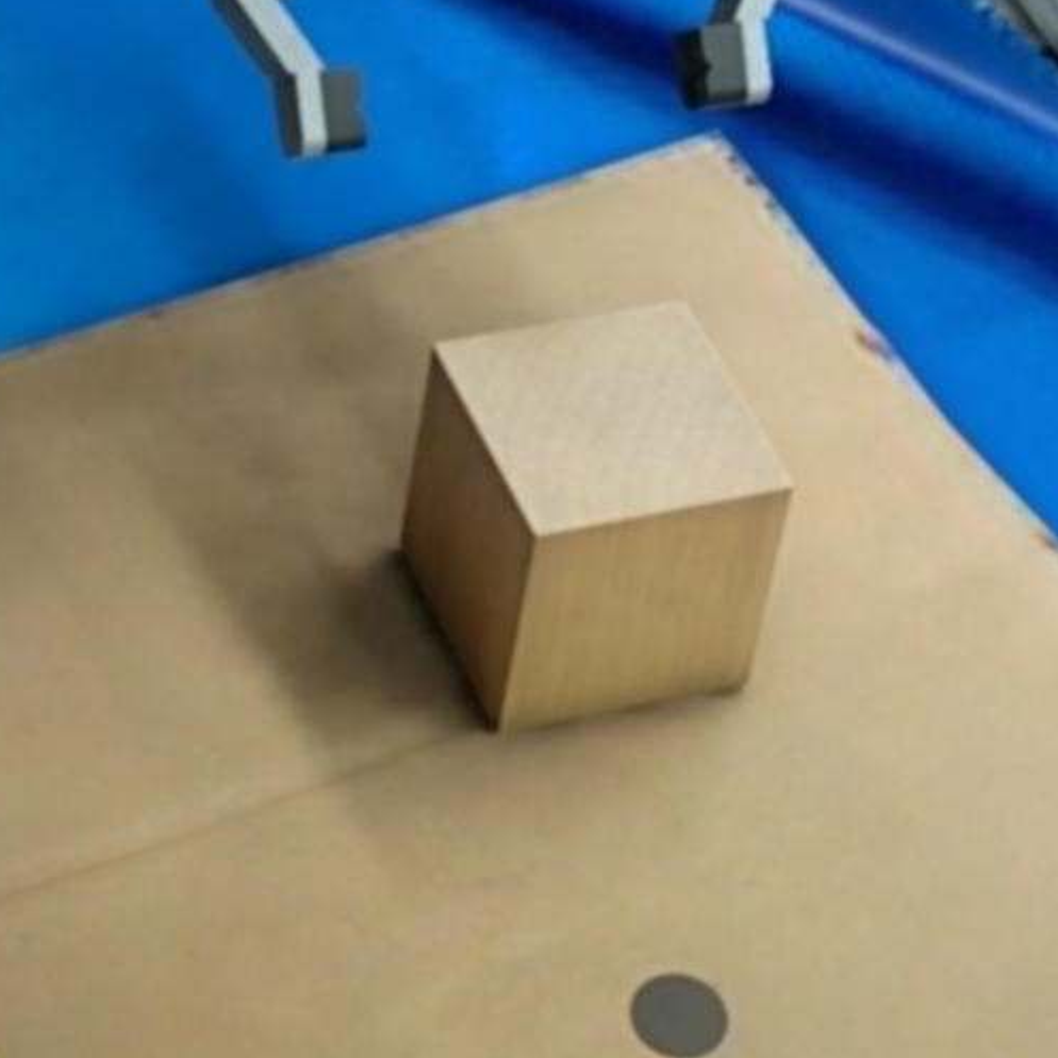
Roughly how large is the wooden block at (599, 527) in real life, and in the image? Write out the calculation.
Real span ≈ 8.3 cm
Edge pixels: (558, 321), (634, 704)
Apparent span = √((634 - 558)² + (704 - 321)²) = 390 px
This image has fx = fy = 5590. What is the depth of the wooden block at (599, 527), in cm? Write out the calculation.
Distance from the camera = focal length × real span / apparent span = 5590 × 8.3 / 390 = 119.0 cm
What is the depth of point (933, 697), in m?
1.21
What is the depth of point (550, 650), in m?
1.17
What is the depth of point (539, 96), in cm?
136.3
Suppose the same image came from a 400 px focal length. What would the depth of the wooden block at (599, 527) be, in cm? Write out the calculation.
Distance from the camera = focal length × real span / apparent span = 400 × 8.3 / 390 = 8.5 cm
